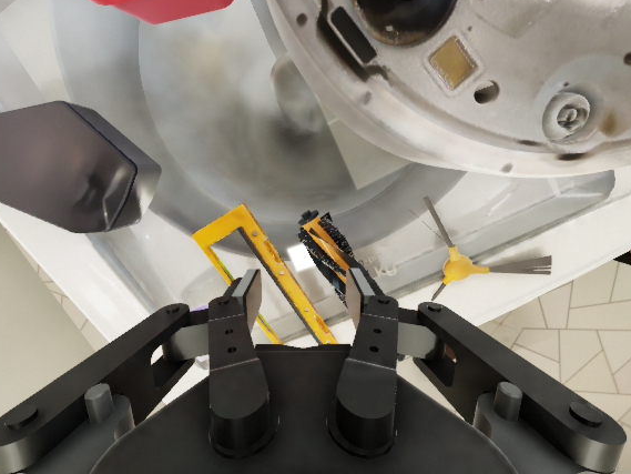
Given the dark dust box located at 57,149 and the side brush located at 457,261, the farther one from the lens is the side brush.
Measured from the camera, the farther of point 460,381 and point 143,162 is point 143,162.
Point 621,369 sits 131.1 centimetres from the camera.
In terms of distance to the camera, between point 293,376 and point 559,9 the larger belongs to point 559,9.
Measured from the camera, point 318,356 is 7.8 centimetres away.
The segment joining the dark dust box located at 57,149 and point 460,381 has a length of 29.0 centimetres.
